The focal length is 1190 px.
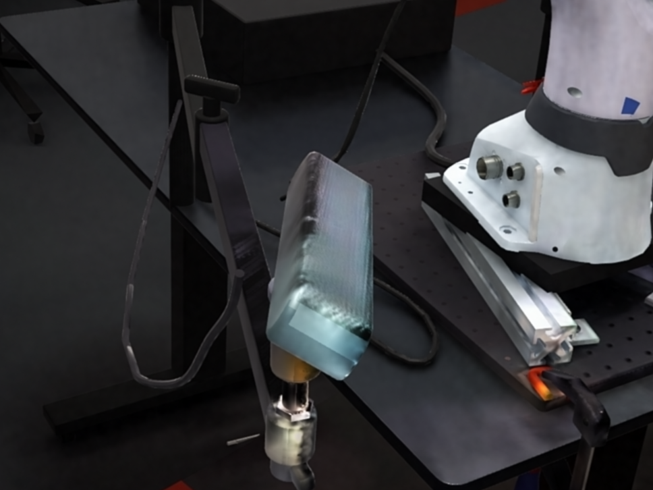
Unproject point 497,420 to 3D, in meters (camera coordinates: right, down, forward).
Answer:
(0.146, 0.150, 1.017)

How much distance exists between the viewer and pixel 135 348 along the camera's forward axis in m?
2.310

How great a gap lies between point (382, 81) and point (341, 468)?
732 millimetres

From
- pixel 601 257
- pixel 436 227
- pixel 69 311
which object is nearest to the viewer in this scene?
pixel 601 257

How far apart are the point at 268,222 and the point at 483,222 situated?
0.251 meters

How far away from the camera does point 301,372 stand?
0.592 m

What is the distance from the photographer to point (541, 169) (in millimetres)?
1088

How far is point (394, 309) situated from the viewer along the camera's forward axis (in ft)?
3.790

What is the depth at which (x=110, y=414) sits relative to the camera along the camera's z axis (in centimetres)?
205.8

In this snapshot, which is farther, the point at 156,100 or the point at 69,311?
the point at 69,311

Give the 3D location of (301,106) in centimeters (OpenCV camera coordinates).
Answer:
(-3.2, -18.2, 155.8)

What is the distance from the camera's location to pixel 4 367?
2.235 meters

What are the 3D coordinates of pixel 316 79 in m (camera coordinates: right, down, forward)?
(-0.013, -0.228, 1.640)

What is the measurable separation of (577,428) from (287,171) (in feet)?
1.743

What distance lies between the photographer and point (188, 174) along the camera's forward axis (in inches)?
50.70

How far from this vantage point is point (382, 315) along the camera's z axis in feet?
3.756

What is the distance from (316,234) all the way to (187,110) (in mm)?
490

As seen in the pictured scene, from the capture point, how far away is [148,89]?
61.93 inches

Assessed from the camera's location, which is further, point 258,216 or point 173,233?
point 173,233

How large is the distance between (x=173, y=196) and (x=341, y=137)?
0.897 ft

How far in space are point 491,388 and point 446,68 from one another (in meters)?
0.754

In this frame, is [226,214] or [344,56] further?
[344,56]

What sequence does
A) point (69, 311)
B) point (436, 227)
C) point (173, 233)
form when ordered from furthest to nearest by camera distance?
point (69, 311)
point (173, 233)
point (436, 227)
